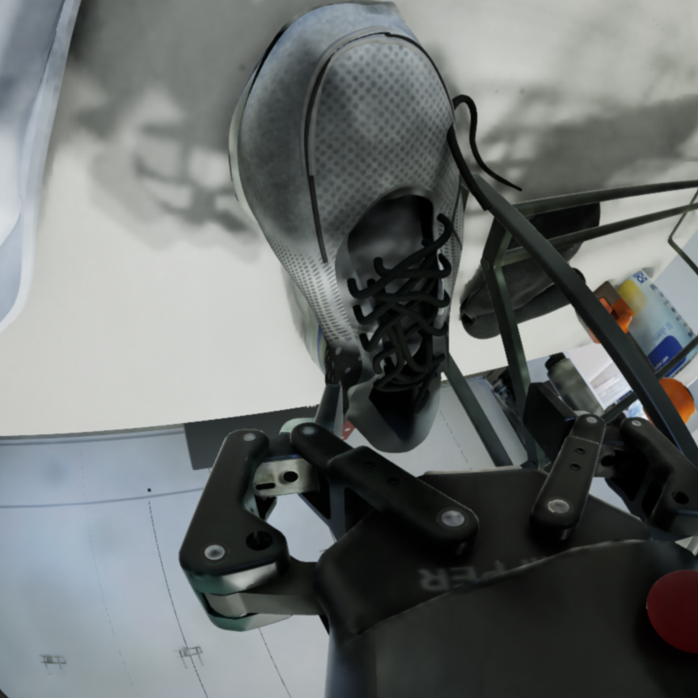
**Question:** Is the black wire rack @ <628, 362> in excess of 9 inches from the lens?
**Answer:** No

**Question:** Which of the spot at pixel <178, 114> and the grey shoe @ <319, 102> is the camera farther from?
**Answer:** The spot at pixel <178, 114>

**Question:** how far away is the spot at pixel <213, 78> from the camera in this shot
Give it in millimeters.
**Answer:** About 113 millimeters

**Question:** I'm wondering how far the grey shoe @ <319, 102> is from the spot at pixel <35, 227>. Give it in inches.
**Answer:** About 4.6 inches

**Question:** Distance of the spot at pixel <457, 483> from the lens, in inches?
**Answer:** About 3.5 inches

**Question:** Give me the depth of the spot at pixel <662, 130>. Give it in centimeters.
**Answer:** About 21.2 centimeters

